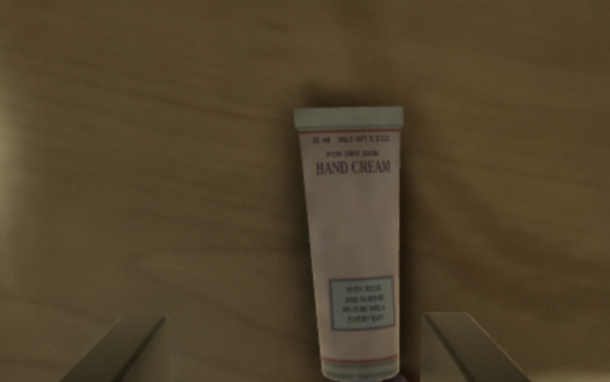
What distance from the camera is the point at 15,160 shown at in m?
0.174

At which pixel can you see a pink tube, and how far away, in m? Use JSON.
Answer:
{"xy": [367, 340], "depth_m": 0.158}

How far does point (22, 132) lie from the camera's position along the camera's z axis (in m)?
0.173

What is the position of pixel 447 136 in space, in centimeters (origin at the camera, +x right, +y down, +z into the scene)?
(3.9, -1.5, 17.5)

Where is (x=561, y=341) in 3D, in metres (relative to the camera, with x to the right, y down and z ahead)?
(0.071, 0.042, 0.178)

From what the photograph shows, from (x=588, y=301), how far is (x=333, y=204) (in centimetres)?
7.7

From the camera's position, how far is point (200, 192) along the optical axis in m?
0.175

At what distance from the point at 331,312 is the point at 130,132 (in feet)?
0.237

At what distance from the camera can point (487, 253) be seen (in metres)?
0.177

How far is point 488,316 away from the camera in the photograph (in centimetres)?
17.8

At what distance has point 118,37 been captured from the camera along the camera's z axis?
6.78 inches

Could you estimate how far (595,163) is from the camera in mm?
176

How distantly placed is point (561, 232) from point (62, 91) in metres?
0.141

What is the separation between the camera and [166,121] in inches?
6.84

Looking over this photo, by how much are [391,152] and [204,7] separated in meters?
0.063
